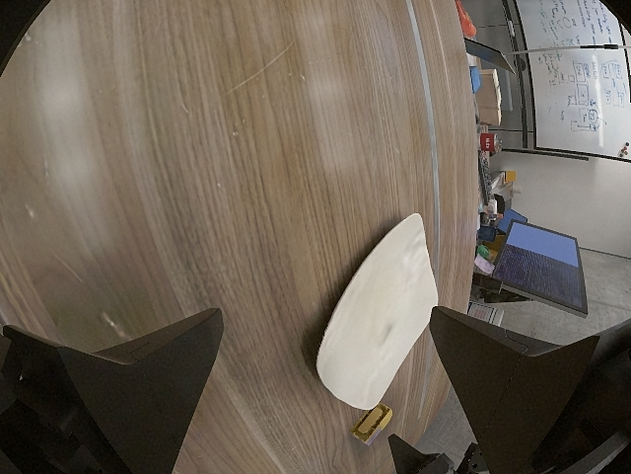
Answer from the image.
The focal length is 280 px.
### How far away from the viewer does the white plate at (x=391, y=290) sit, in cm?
Depth: 31.7 cm.

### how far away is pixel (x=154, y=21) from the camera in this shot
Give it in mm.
The camera is 105 mm from pixel (x=154, y=21).

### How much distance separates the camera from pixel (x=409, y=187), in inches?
12.5 in.

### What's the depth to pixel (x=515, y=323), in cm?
Maybe 111.8 cm.

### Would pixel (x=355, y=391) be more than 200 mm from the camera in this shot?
yes

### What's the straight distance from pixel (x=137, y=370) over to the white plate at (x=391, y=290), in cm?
Looks like 29.9 cm.

